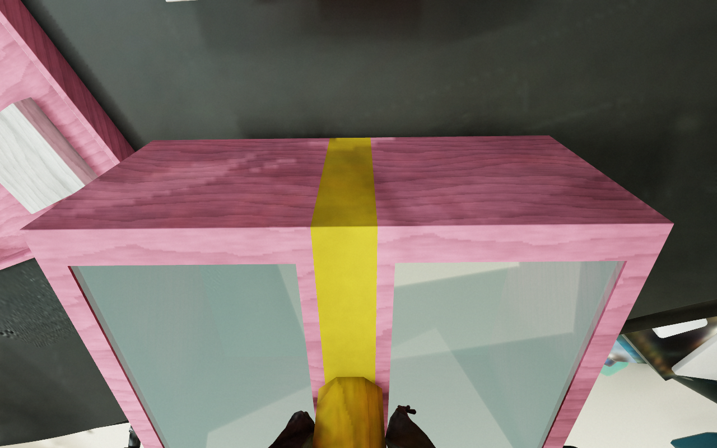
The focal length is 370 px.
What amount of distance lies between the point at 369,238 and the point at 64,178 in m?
0.160

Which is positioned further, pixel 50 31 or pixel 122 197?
pixel 50 31

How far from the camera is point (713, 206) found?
0.570 ft

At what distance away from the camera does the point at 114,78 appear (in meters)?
0.147

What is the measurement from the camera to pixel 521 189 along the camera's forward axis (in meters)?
0.091

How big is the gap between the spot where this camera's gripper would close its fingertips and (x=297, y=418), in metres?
0.015

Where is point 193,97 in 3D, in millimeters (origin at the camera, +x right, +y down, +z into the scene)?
(-67, -52, 151)

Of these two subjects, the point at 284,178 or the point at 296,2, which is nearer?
the point at 284,178

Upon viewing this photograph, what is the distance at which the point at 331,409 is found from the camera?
0.095 metres

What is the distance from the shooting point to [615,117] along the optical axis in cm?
15.2

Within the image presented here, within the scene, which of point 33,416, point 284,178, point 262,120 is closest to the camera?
point 284,178

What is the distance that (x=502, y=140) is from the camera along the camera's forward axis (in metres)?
0.123

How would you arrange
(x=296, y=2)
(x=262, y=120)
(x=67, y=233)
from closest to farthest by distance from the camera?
(x=67, y=233) → (x=296, y=2) → (x=262, y=120)

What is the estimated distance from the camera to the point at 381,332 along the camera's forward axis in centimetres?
9.3

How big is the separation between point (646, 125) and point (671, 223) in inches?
4.05

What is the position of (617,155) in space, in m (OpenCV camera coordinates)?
(0.113, -0.030, 0.161)

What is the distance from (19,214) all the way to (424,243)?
203 millimetres

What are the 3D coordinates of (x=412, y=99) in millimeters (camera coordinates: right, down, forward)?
(22, -50, 150)

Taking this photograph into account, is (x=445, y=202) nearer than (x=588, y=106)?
Yes

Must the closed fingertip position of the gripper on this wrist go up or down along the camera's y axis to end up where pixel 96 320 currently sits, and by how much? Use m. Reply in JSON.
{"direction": "up", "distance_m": 0.029}

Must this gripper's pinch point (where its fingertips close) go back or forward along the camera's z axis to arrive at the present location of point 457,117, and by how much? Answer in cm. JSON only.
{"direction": "forward", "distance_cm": 5.0}

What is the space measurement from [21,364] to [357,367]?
281 millimetres

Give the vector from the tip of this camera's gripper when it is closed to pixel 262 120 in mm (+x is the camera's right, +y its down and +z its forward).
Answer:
(-38, -97, 52)

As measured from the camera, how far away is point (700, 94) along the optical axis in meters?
0.146

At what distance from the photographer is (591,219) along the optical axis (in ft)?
0.256

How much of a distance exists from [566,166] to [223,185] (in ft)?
0.306

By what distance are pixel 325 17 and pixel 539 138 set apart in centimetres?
8.7
